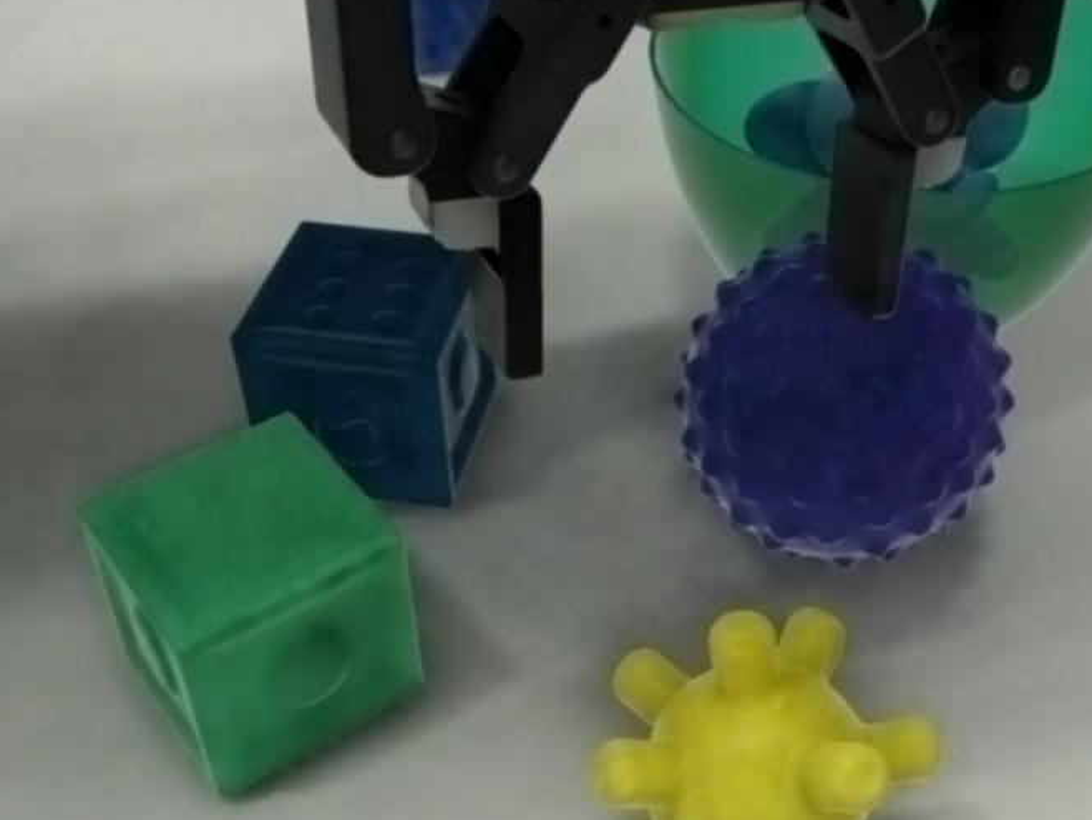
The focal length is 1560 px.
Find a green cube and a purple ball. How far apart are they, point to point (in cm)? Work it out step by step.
Green cube: at (259, 616), depth: about 33.1 cm
Purple ball: at (805, 468), depth: about 36.6 cm
Offset in the image plane: about 12.2 cm
Depth offset = 36.6 - 33.1 = 3.5 cm
Straight-line distance = sqrt(offset in the image plane^2 + depth offset^2) = sqrt(12.2^2 + 3.5^2) = 12.7 cm
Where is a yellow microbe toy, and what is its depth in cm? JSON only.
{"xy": [797, 787], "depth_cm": 30.5}
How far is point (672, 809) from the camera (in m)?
0.31
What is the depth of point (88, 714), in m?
0.38
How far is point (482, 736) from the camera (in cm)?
37.2
